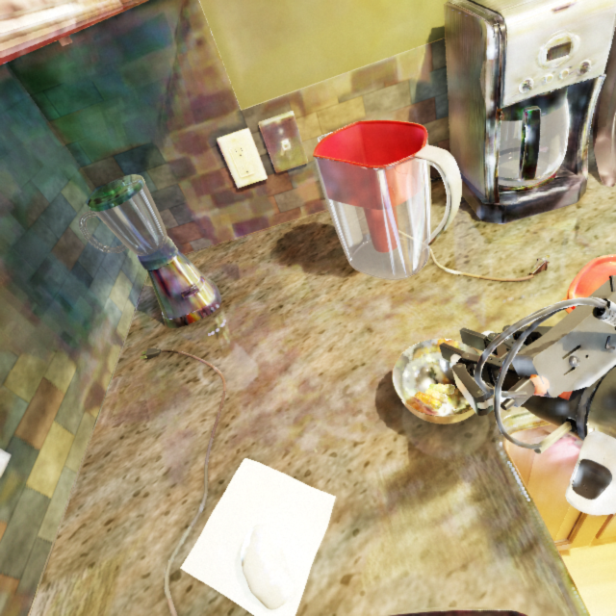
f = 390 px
(1) depth from camera for the power cord @ 538,267
Answer in m. Digits only.
Solution: 0.644
(2) What is the direct line distance between the blender jug @ 129,206 and the spot at 292,523 in m? Digits only.
Solution: 0.560
(3) Who's farther from the camera here, the spot at 550,193 or the clear container @ 365,198?
Solution: spot at 550,193
